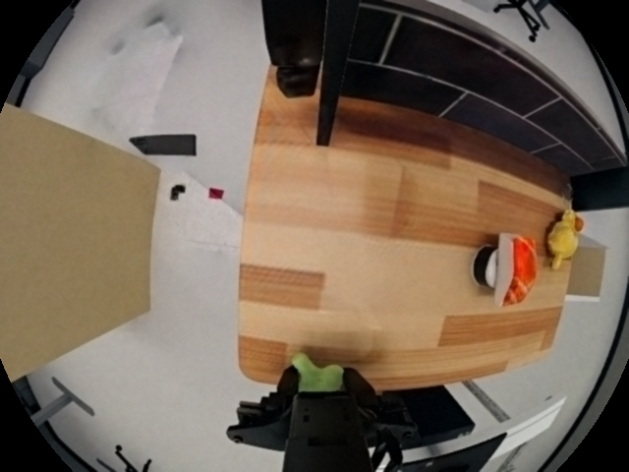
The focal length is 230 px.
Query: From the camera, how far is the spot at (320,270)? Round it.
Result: Around 7 inches.
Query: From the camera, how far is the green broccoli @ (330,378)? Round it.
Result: Around 5 inches.
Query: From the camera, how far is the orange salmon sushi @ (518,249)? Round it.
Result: Around 5 inches.
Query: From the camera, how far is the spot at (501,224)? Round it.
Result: Around 7 inches.
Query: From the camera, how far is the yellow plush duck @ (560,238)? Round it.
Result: Around 6 inches.
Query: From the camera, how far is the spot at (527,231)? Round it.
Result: Around 7 inches.
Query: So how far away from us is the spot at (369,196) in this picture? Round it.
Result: Around 7 inches.
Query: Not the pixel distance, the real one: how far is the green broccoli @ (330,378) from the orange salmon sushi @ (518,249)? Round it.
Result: Around 6 inches.
